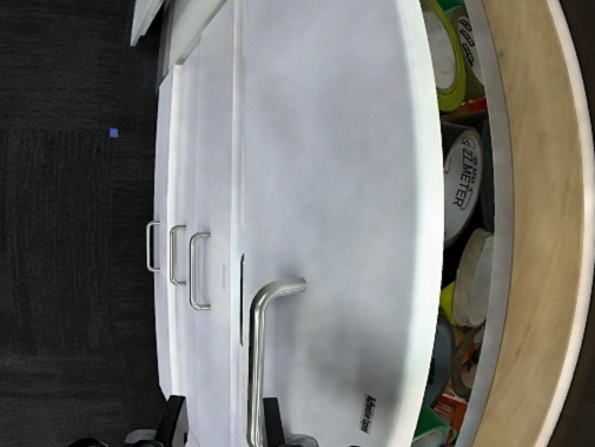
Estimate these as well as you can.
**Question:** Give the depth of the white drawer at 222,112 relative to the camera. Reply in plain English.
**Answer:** Somewhere near 39.6 cm.

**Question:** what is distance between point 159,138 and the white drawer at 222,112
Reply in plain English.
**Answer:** Around 35.3 cm, point to point.

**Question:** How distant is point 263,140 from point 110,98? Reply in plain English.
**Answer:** Roughly 75.8 cm.

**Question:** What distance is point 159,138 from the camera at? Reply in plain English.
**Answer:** The camera is 67.7 cm from point 159,138.

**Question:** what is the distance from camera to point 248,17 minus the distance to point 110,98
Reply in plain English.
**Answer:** Close to -51.8 cm.

